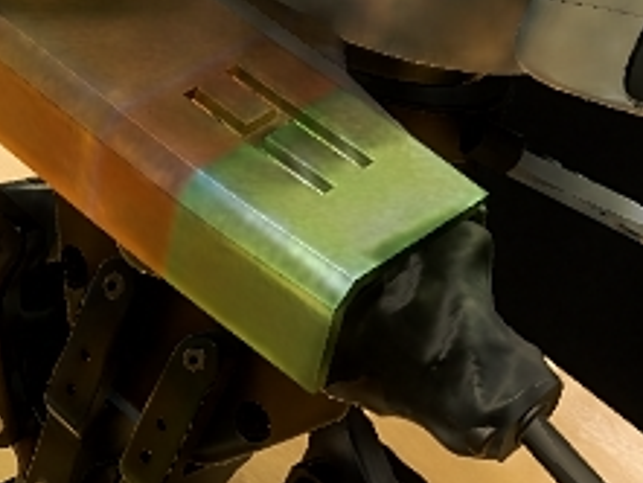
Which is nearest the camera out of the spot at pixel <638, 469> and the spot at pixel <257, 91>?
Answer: That would be the spot at pixel <257, 91>.
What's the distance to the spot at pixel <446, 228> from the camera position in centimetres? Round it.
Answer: 27cm, roughly.
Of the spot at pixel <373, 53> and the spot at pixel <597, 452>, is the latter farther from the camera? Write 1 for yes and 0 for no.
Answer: 1
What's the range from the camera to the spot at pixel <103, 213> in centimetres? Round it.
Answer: 28cm from the camera.
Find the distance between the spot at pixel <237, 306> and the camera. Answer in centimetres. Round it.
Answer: Looks like 27cm.
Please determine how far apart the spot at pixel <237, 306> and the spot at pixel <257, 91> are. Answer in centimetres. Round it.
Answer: 4cm
